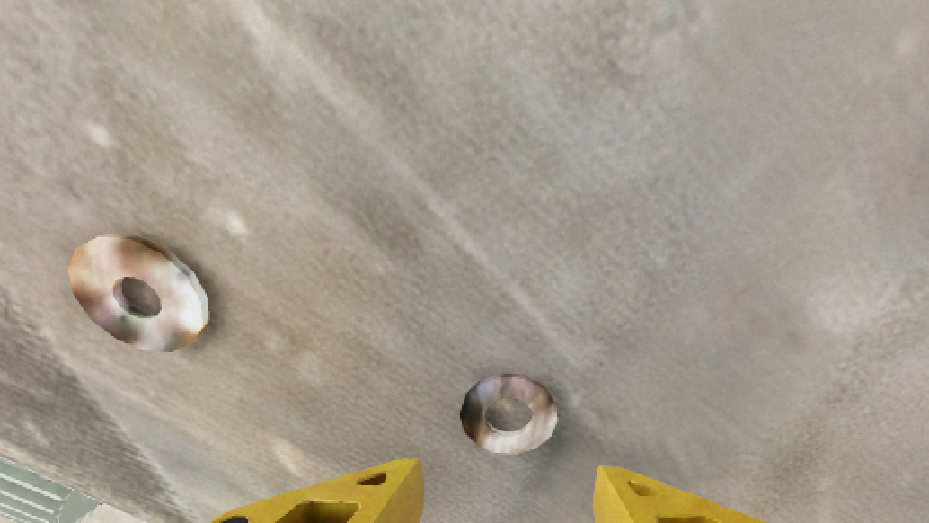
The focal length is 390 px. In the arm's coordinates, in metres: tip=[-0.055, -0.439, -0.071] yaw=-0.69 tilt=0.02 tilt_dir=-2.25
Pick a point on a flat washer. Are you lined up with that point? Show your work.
Flat washer: at (480, 398)
Spot straight below the gripper: (509, 423)
Gap right in the image: about -0.007 m
Gap up in the image: about 0.010 m
Image right, in the arm's axes = (cos(yaw), sin(yaw)) = (cos(-0.69), sin(-0.69)) = (0.771, -0.637)
Image up, in the arm's axes = (-sin(yaw), cos(yaw)) = (0.637, 0.771)
Move = gap right * image right + gap up * image up = -0.007 * (0.771, -0.637) + 0.010 * (0.637, 0.771) = (0.001, 0.012) m
Target = tip + move = (-0.055, -0.439) + (0.001, 0.012) = (-0.054, -0.427) m
Distance to move = sqrt(0.001^2 + 0.012^2) = 0.012 m
Lined up (within 0.02 m)? 0.012 < 0.02, so yes
